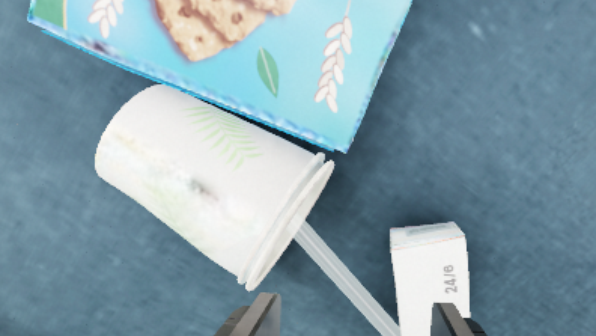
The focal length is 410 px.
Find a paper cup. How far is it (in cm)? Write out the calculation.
Pixel: (217, 177)
Edge pixels: (117, 111), (278, 216)
Apparent size = sqrt((278 - 117)**2 + (216 - 111)**2) = 192 px
Physical size ~ 8.0 cm
Distance from the camera = focal length * physical size / apparent size = 410 * 8.0 / 192 = 17.1 cm
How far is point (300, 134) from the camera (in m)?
0.171
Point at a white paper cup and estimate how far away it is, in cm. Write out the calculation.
Pixel: (280, 231)
Edge pixels: (246, 289), (328, 161)
Apparent size = sqrt((328 - 246)**2 + (289 - 161)**2) = 152 px
Physical size ~ 6.4 cm
Distance from the camera = focal length * physical size / apparent size = 410 * 6.4 / 152 = 17.3 cm
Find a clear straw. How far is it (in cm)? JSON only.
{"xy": [384, 327], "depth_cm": 23.0}
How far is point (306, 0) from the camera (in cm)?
15.0
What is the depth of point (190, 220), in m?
0.167
